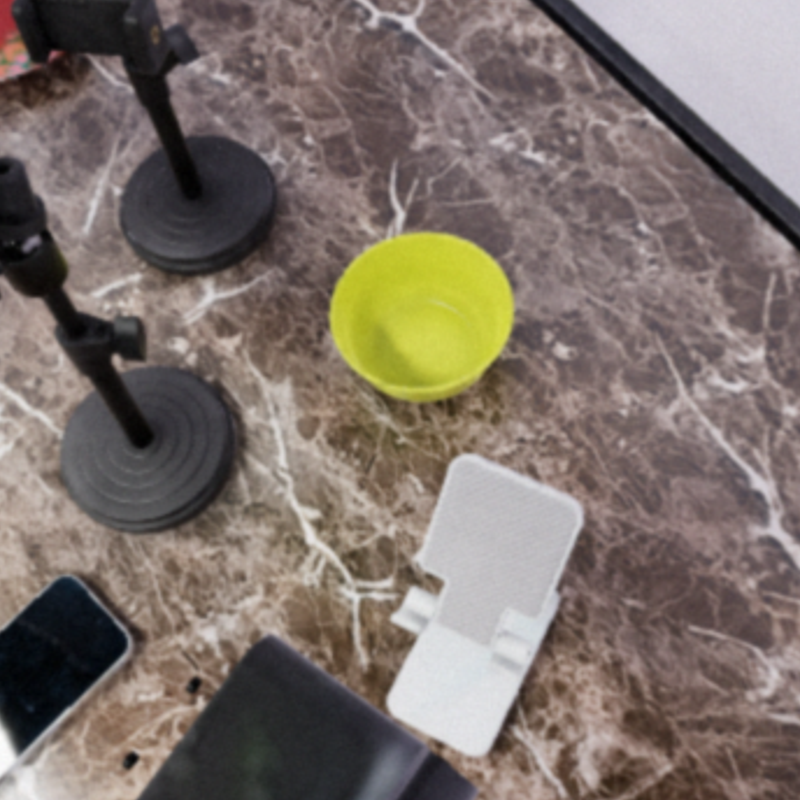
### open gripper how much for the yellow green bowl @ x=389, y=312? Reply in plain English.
The yellow green bowl @ x=389, y=312: about 109 mm.

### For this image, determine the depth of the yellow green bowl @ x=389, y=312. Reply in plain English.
Maybe 669 mm.

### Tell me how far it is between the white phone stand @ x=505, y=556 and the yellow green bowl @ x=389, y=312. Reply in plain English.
That's roughly 257 mm.

